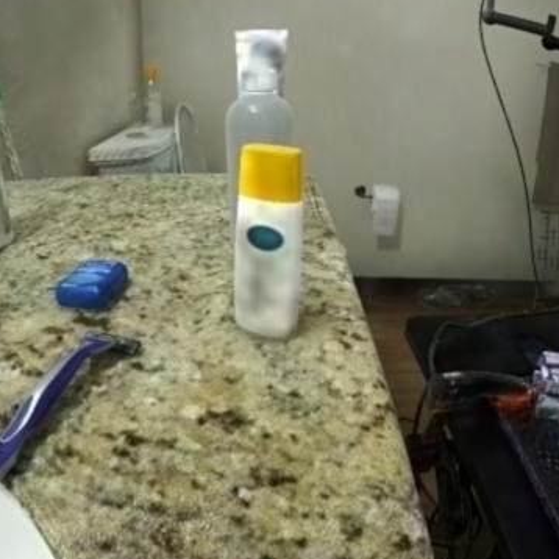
What gripper opening do I need for the small bottle at pixel <274, 289>?
~40 millimeters.
what is distance of the purple razor at pixel <41, 392> to the camera
~206 millimeters.
